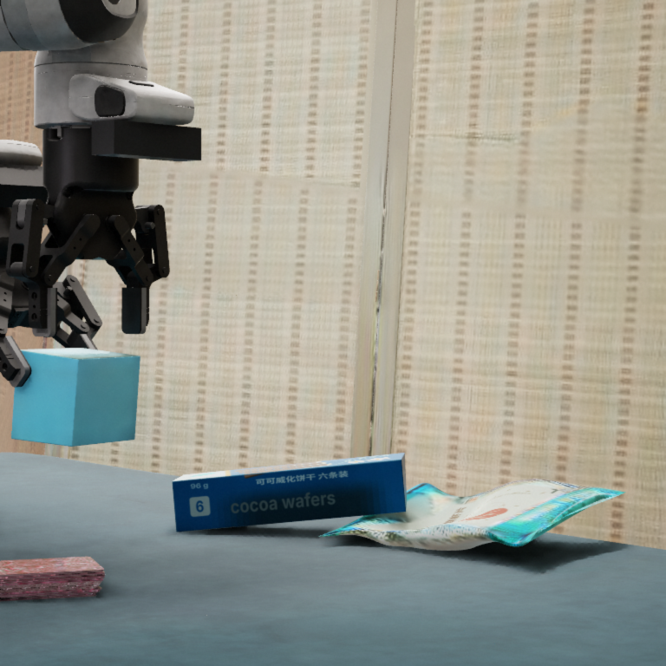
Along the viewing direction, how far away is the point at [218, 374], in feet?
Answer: 6.5 feet
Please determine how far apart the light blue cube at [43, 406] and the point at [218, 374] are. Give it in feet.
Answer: 2.1 feet
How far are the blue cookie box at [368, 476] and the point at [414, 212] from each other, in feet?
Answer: 1.4 feet
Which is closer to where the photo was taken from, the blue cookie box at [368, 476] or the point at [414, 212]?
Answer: the blue cookie box at [368, 476]
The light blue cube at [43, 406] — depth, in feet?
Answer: 4.4 feet
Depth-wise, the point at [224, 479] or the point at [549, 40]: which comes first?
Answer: the point at [224, 479]
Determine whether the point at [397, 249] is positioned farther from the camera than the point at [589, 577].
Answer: yes
